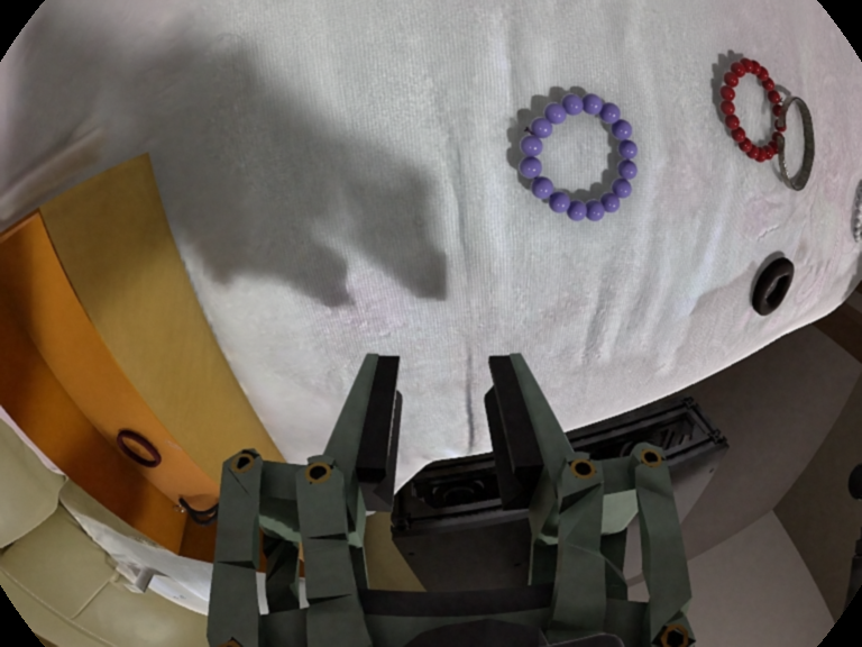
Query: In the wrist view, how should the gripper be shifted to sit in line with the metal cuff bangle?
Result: 23.9 centimeters to the right and 10.0 centimeters up in the end effector's frame.
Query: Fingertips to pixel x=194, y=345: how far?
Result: 11.9 centimeters.
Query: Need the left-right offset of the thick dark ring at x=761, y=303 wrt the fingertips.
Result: Best guess: 22.5 centimeters to the right.
